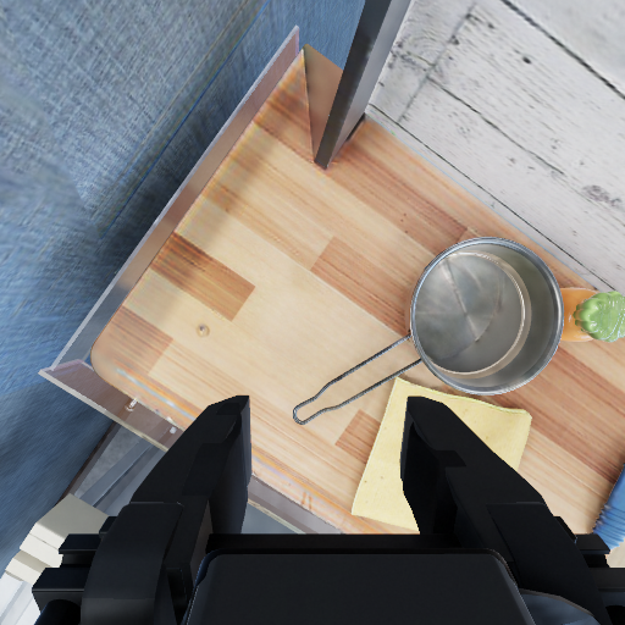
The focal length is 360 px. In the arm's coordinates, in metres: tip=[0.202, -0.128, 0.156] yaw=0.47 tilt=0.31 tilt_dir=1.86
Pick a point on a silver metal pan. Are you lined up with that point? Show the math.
Silver metal pan: at (507, 304)
Going straight down, the gripper lands at: (305, 356)
Error right in the picture: about 0.146 m
Error up in the picture: about 0.037 m
Picture right, in the arm's axes = (cos(yaw), sin(yaw)) = (cos(0.47), sin(0.47)) = (0.892, 0.453)
Picture up, in the arm's axes = (-sin(yaw), cos(yaw)) = (-0.453, 0.892)
Move = error right * picture right + error up * picture up = 0.146 * (0.892, 0.453) + 0.037 * (-0.453, 0.892) = (0.113, 0.099) m
Goal = tip + move = (0.202, -0.128) + (0.113, 0.099) = (0.315, -0.029) m
Distance to move = sqrt(0.113^2 + 0.099^2) = 0.150 m
Lined up (within 0.02 m)? 0.150 >= 0.02, so no
